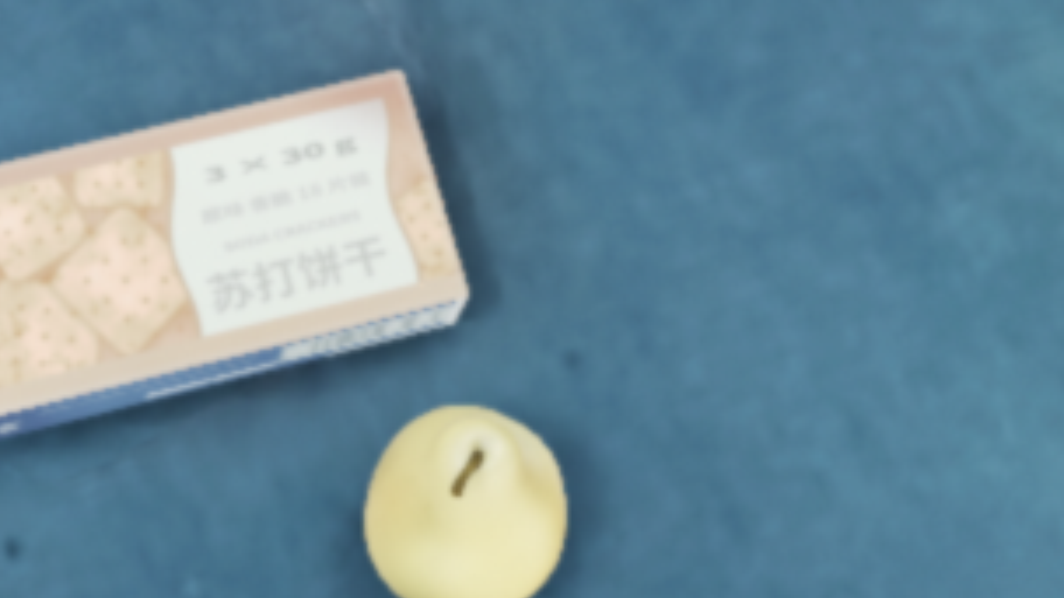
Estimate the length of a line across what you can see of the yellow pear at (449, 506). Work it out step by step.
Actual size ≈ 7.0 cm
Edges: (374, 469), (556, 560)
Apparent size = √((556 − 374)² + (560 − 469)²) = 203 px
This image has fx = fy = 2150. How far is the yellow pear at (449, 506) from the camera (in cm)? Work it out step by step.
Depth = focal length × actual size ÷ apparent size = 2150 × 7.0 ÷ 203 = 74.1 cm
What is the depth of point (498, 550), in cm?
72.1
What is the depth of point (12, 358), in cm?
74.3
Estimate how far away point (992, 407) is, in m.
0.817
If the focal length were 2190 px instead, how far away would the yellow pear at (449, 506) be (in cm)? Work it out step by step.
Depth = focal length × actual size ÷ apparent size = 2190 × 7.0 ÷ 203 = 75.5 cm
